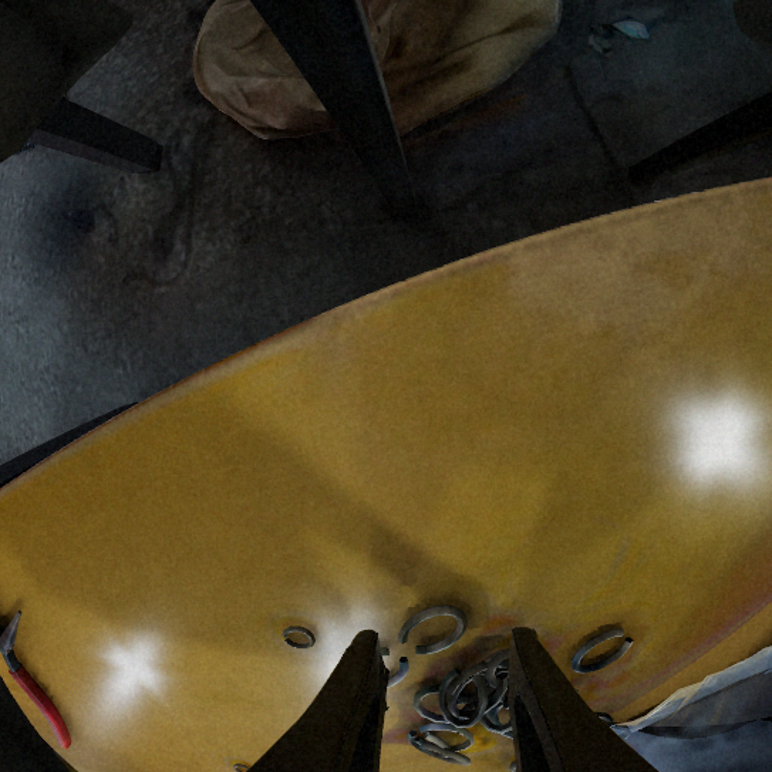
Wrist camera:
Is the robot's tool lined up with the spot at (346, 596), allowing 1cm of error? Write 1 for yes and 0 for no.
0
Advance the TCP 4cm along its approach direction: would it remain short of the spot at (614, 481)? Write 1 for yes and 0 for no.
0
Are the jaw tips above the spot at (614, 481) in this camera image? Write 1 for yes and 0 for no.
0
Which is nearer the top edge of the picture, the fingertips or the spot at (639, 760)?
the fingertips
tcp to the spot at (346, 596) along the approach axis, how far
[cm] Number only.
1
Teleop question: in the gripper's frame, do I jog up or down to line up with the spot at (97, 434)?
up
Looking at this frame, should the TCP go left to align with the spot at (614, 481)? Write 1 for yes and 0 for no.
0
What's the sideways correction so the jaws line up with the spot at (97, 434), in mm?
left 87
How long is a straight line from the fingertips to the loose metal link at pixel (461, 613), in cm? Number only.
1
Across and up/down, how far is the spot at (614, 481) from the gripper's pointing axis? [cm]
right 4; up 4
